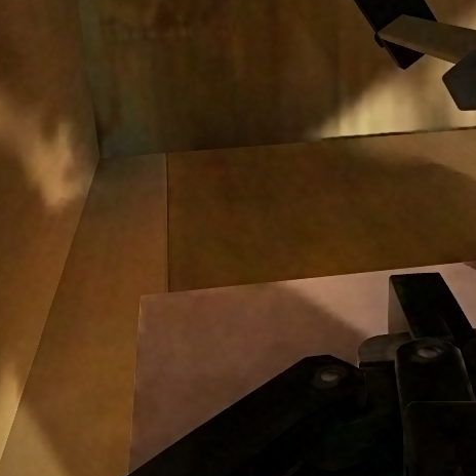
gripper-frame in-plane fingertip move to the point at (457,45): Right: 36 mm, up: 53 mm.
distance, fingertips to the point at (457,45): 130 mm.
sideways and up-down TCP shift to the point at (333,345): Left: 16 mm, down: 25 mm.
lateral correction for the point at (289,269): Left.
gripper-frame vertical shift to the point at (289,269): Down: 131 mm.
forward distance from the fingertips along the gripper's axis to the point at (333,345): 28 mm.
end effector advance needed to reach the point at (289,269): 347 mm.
